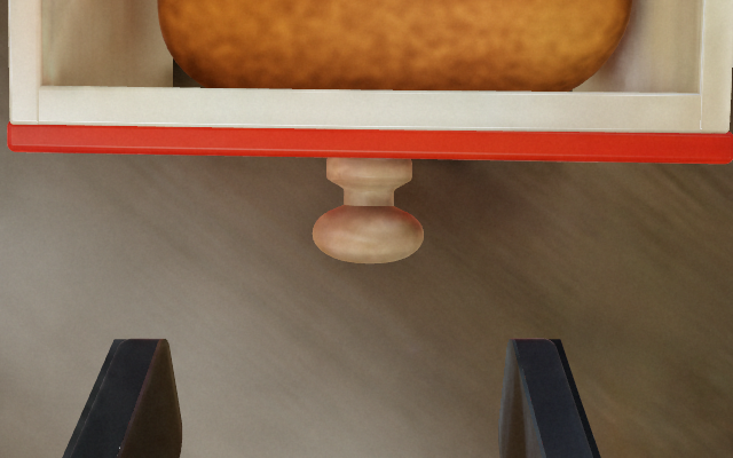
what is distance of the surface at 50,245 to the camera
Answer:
Roughly 22.7 centimeters
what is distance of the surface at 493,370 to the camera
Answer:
Roughly 22.8 centimeters
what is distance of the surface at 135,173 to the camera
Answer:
Roughly 22.6 centimeters
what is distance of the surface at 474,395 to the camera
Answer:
Roughly 22.8 centimeters
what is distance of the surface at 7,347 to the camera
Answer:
Roughly 22.9 centimeters
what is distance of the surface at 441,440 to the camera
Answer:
Roughly 22.8 centimeters
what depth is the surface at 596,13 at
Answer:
Roughly 15.3 centimeters
